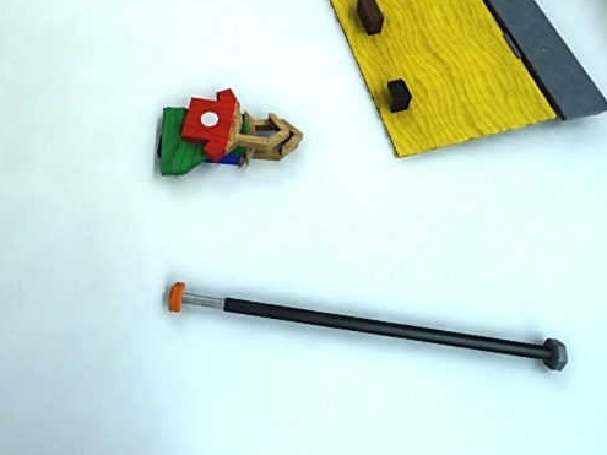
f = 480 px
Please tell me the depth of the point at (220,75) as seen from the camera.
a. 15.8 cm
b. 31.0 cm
b.

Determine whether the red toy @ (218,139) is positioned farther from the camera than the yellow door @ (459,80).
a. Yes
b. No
b.

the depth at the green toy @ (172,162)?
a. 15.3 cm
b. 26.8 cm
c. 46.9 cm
b.

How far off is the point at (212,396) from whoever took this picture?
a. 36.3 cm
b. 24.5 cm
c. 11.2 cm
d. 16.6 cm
b.

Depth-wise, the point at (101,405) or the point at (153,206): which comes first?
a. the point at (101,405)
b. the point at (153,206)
a.

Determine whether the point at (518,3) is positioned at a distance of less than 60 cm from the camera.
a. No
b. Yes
b.

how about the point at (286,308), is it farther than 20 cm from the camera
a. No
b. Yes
b.

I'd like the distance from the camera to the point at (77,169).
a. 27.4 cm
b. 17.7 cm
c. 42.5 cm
a.

